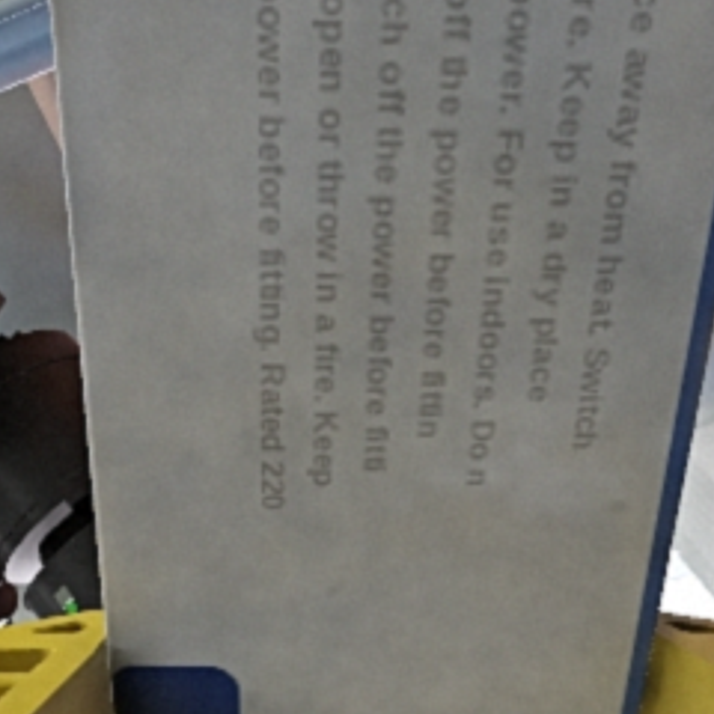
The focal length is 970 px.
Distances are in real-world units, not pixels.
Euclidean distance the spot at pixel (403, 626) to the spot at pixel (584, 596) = 1.9 centimeters
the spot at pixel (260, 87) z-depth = 8.3 centimeters
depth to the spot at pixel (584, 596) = 9.9 centimeters
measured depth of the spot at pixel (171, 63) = 8.2 centimeters
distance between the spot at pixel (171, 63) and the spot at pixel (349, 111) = 1.5 centimeters
